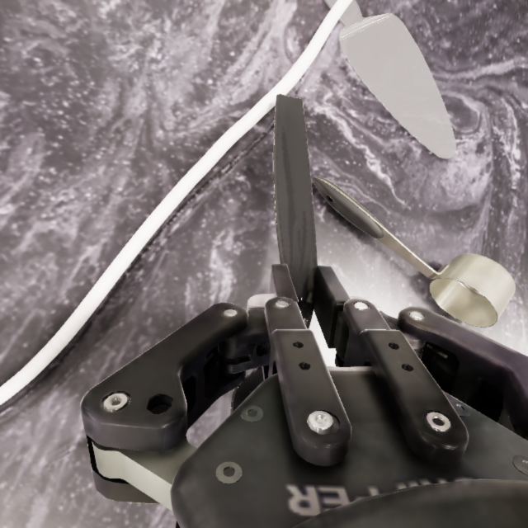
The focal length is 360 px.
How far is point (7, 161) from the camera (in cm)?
24.3
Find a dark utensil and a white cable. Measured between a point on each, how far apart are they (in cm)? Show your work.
Dark utensil: pixel (300, 192), depth ≈ 19.7 cm
White cable: pixel (63, 333), depth ≈ 20.7 cm
Difference across the image ≈ 15.4 cm
Depth difference = 20.7 − 19.7 = 1.0 cm
Total distance = √(difference across the image² + depth difference²) = √(15.4² + 1.0²) = 15.4 cm
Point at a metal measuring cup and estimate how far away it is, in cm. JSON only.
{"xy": [454, 288], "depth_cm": 24.9}
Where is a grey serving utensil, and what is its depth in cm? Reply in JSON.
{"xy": [402, 75], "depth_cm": 27.4}
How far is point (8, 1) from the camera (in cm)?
26.8
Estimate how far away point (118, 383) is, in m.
0.088
